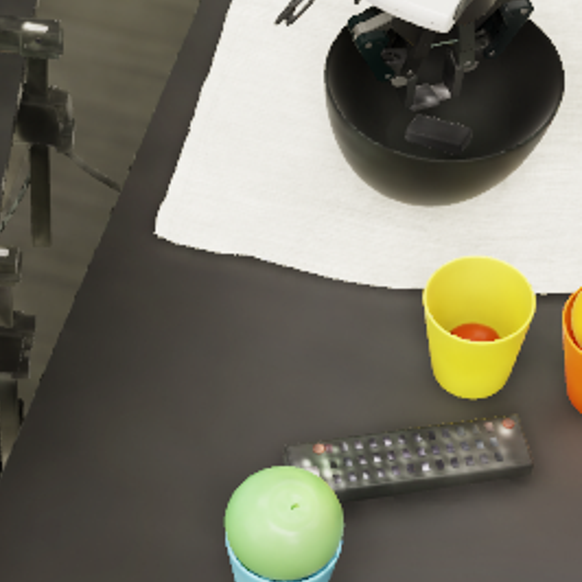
Taking depth into account, the black remote at 370,462 and the green sphere at 278,545 are 0.2 m apart.
The black remote at 370,462 appears at a camera distance of 2.1 m.
Along the camera's viewing axis, the yellow cup at 480,300 is 2.2 m out.
